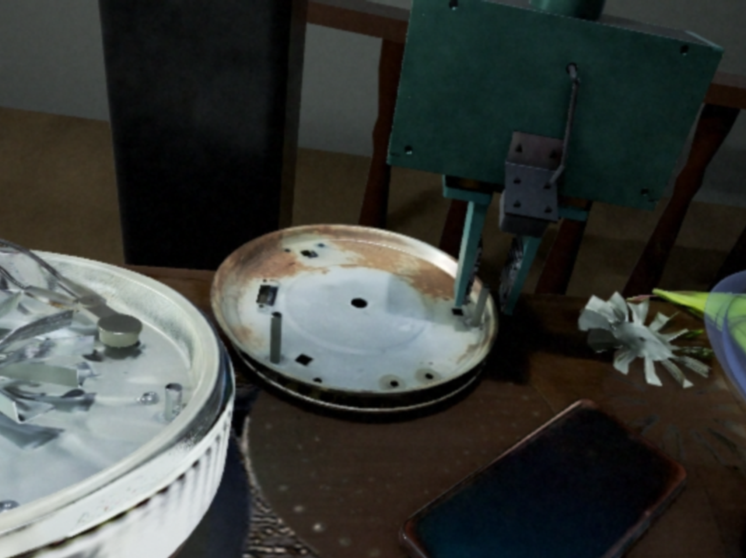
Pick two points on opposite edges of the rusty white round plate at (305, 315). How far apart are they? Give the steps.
True size ≈ 18.4 cm
Edges: (211, 289), (498, 330)
Apparent size = sqrt((498 - 211)^2 + (330 - 289)^2) = 290 px
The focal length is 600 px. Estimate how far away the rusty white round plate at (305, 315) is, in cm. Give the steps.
Distance from the camera = focal length * true size / apparent size = 600 * 18.4 / 290 = 38.1 cm
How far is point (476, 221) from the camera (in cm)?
34.5
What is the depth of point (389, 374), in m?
0.346
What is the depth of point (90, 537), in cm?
15.9
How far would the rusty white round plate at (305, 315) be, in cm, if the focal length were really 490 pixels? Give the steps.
Distance from the camera = focal length * true size / apparent size = 490 * 18.4 / 290 = 31.1 cm
